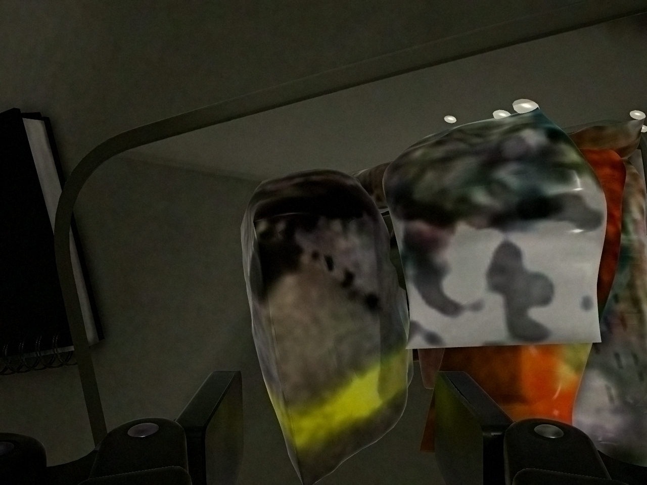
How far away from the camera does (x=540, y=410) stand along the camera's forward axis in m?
0.126

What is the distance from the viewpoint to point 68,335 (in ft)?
0.910

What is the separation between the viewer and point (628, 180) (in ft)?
0.541

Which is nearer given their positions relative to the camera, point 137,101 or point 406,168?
point 406,168

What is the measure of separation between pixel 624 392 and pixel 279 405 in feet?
0.303

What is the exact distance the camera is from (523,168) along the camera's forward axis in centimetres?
11.1

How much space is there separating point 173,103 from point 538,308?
0.219 metres

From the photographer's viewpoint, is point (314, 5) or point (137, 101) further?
point (137, 101)

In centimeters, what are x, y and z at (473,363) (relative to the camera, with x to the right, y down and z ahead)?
(4.1, 3.3, 13.6)

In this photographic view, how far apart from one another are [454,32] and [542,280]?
14.9 cm

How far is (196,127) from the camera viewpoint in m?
0.094

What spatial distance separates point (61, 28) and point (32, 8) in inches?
0.93

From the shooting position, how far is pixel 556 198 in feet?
0.348

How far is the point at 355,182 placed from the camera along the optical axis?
5.67 inches

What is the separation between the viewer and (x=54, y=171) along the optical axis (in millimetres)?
285

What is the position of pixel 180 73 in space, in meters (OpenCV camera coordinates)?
(-0.075, -0.088, 0.260)

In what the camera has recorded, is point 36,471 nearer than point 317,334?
Yes
